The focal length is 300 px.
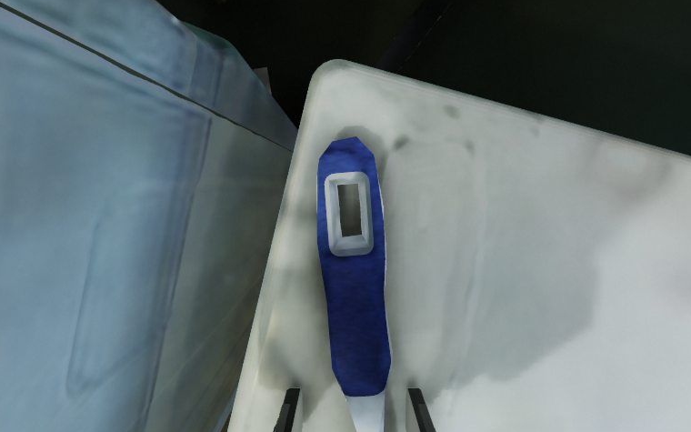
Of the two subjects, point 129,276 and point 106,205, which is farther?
point 129,276

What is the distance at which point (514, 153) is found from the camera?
12.8cm

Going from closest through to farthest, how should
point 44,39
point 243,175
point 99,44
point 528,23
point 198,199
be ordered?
point 44,39, point 99,44, point 198,199, point 243,175, point 528,23

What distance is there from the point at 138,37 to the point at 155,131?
0.049 meters

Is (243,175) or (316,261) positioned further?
(243,175)

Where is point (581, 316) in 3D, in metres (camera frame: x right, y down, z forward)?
(0.108, 0.046, 0.138)

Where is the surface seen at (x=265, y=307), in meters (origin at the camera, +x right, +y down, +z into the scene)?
(-0.036, 0.041, 0.136)

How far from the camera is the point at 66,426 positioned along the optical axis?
0.172 m

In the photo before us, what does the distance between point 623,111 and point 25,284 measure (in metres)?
1.469

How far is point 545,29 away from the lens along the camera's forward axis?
3.299 feet

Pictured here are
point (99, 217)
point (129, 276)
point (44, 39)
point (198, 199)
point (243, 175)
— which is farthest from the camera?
point (243, 175)

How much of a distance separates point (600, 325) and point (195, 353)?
0.388m

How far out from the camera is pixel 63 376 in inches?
6.22

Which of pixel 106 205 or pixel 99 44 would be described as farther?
pixel 106 205

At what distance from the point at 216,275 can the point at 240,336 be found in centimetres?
31.0

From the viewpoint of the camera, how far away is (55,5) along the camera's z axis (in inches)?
4.10

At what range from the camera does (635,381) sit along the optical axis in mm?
144

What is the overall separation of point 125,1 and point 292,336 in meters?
0.163

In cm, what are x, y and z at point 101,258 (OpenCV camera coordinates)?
(-13.2, 2.3, 16.4)

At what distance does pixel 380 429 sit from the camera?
0.124 meters

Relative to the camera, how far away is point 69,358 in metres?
0.159

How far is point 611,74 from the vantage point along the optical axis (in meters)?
1.023

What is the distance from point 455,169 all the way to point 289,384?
12.2 centimetres
